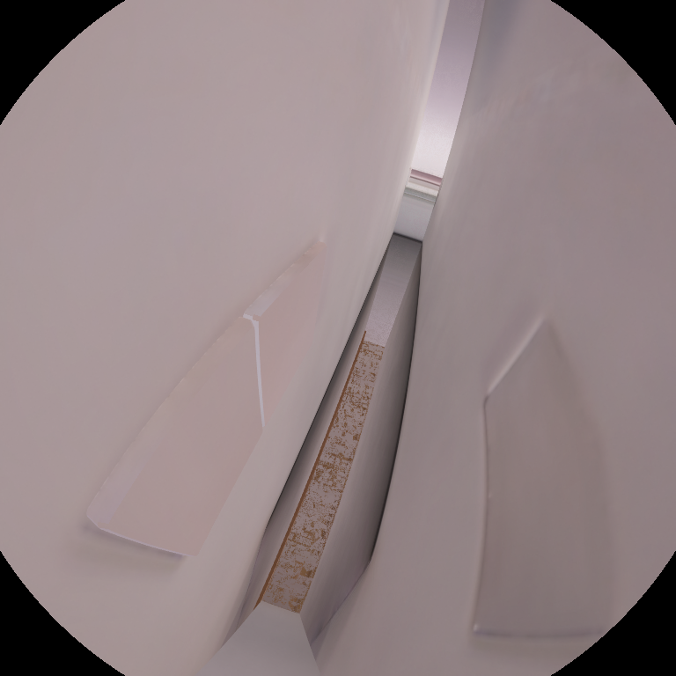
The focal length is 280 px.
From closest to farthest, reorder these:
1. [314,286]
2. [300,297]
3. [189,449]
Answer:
[189,449], [300,297], [314,286]

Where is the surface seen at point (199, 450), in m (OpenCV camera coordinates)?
(-0.047, 0.038, 0.080)

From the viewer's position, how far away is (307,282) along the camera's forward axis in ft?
0.492

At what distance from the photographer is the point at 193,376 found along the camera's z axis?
0.074 metres

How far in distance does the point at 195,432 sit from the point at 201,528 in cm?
6.0

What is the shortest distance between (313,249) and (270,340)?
0.203ft

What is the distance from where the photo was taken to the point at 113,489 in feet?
0.143

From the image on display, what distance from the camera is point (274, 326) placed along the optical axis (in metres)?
0.121

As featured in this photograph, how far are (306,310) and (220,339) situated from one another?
0.277 feet

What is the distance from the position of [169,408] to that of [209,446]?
3.0cm

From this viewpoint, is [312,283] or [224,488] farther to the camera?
[312,283]

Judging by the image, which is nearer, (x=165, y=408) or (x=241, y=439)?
(x=165, y=408)

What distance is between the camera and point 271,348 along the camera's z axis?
0.416ft

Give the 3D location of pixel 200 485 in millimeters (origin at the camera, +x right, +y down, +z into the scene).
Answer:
(-53, 56, 86)

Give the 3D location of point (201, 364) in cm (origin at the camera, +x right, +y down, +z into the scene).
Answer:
(-4.3, 0.8, 7.8)

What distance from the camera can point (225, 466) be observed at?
0.108 metres

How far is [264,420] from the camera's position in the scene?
15.1 centimetres

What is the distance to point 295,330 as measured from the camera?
0.516ft

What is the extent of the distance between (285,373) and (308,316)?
0.130 ft

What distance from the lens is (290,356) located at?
16.4 cm

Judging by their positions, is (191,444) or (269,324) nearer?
(191,444)

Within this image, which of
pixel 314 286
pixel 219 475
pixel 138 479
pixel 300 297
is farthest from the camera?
pixel 314 286

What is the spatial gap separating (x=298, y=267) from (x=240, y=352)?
0.058 m
